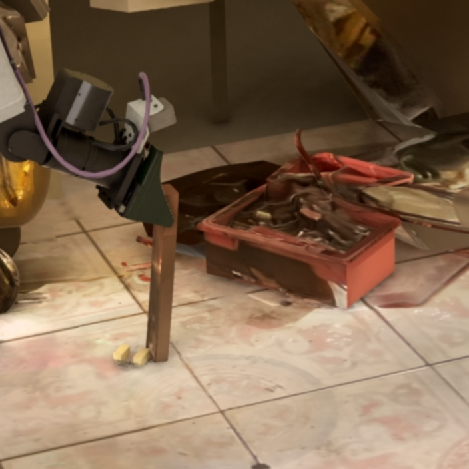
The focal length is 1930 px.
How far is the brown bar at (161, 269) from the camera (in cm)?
276.0
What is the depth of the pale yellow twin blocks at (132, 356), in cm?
259.2
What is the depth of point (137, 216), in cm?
252.7
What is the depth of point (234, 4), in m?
3.998
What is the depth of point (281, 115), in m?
3.443
